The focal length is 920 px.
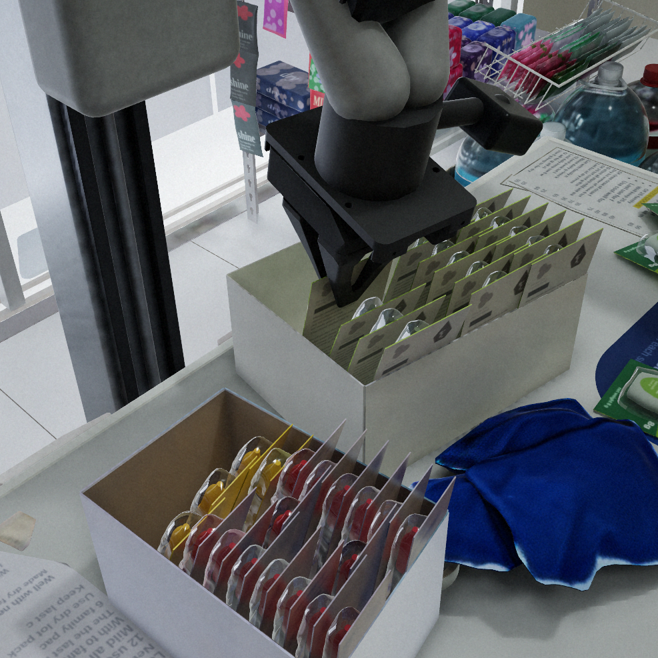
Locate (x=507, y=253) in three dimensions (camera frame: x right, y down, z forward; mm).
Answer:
(107, -46, 555)

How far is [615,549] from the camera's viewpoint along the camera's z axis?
0.472m

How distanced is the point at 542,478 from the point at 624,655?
3.71 inches

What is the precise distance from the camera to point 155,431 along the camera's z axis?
23.16 inches

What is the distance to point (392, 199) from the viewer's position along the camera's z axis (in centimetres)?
45.5

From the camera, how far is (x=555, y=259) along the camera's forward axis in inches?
21.09

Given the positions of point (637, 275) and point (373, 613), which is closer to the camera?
point (373, 613)

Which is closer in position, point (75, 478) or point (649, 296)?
point (75, 478)

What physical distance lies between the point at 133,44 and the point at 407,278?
1.045 ft

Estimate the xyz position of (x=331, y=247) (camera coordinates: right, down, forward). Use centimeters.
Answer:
(0.1, -4.1, 46.8)

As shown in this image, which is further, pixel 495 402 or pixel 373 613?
pixel 495 402

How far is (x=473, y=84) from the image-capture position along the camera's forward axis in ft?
1.634

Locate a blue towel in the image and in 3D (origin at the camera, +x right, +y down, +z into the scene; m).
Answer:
(594, 508), at (0.137, 0.092, 0.480)

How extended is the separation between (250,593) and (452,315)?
18.5 cm

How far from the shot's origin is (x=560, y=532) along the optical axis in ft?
1.534

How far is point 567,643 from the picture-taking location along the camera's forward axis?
469mm

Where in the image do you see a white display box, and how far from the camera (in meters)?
[142,519], 0.483 meters

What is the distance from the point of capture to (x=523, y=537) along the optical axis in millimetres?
465
